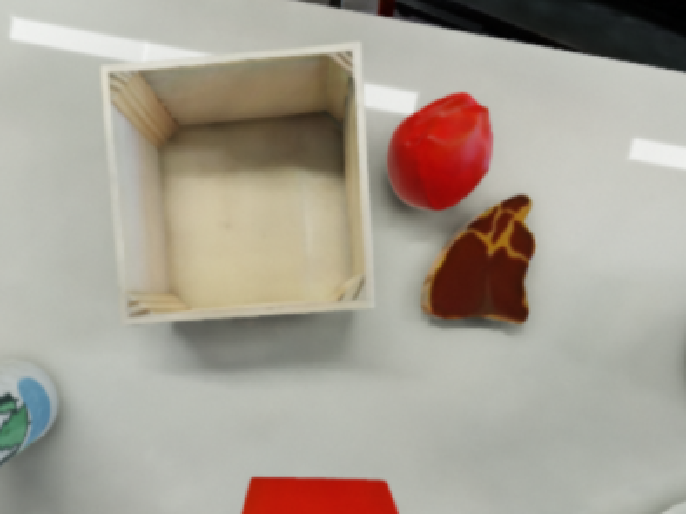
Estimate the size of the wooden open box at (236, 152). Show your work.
Real span ≈ 13.2 cm
Edge pixels: (230, 54), (248, 316)
Apparent span = sqrt((248 - 230)^2 + (316 - 54)^2) = 263 px
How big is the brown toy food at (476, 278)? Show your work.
Real span ≈ 6.6 cm
Edge pixels: (474, 316), (482, 212)
Apparent span = sqrt((482 - 474)^2 + (316 - 212)^2) = 104 px
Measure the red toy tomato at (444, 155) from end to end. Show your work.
Real span ≈ 5.6 cm
Edge pixels: (418, 110), (467, 195)
Apparent span = sqrt((467 - 418)^2 + (195 - 110)^2) = 98 px
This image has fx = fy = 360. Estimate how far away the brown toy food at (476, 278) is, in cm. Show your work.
Depth = focal length * real span / apparent span = 360 * 6.6 / 104 = 22.8 cm
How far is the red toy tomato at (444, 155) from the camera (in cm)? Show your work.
Depth = focal length * real span / apparent span = 360 * 5.6 / 98 = 20.6 cm
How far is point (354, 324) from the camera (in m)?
0.245
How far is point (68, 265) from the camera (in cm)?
24.9
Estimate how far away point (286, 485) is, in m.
0.100
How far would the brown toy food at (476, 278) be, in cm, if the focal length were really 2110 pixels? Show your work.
Depth = focal length * real span / apparent span = 2110 * 6.6 / 104 = 133.9 cm
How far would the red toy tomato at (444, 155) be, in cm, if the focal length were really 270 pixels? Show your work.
Depth = focal length * real span / apparent span = 270 * 5.6 / 98 = 15.4 cm
